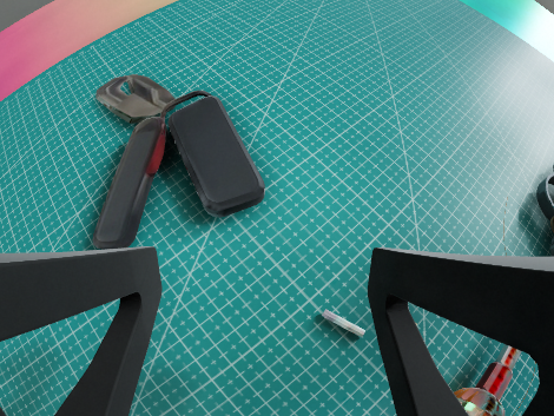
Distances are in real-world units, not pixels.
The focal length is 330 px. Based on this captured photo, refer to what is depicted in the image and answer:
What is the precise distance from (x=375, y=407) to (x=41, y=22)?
39.2cm

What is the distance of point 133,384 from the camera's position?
0.063 m

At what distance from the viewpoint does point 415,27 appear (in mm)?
218

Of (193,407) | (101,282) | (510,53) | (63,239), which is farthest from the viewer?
(510,53)

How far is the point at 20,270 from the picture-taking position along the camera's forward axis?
33 mm

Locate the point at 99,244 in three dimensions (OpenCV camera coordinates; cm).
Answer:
(-7.7, 1.7, 13.0)

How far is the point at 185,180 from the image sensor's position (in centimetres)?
15.1

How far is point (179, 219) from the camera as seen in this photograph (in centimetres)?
14.2

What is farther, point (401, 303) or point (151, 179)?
point (151, 179)

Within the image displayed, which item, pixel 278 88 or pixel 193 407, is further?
pixel 278 88

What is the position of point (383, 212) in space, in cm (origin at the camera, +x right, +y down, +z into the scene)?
(4.9, 0.3, 14.6)

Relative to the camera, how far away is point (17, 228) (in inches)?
5.39

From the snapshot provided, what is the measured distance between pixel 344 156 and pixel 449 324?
0.308 ft

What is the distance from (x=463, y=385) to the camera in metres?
0.112

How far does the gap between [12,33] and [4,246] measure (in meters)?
0.254

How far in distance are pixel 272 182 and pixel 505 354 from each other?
0.127 meters

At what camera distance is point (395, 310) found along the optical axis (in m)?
0.072
